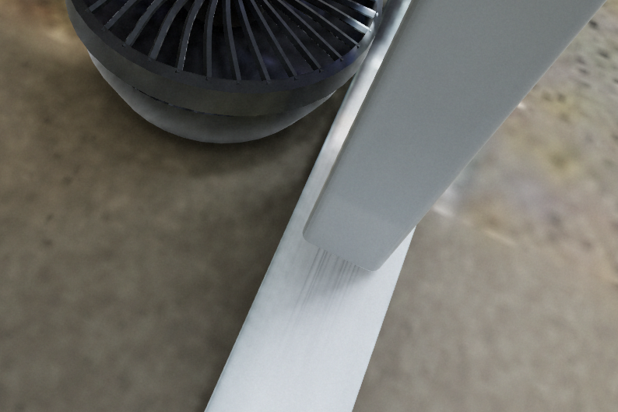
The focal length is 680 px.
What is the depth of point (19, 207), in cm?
44.1
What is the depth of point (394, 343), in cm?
42.2
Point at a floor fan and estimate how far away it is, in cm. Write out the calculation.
Pixel: (267, 8)
Endpoints: (70, 19), (381, 19)
Apparent size = 381 - 70 = 311 px
Real size ≈ 19.6 cm
Depth = focal length * real size / apparent size = 680 * 19.6 / 311 = 42.9 cm
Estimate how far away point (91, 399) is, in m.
0.39
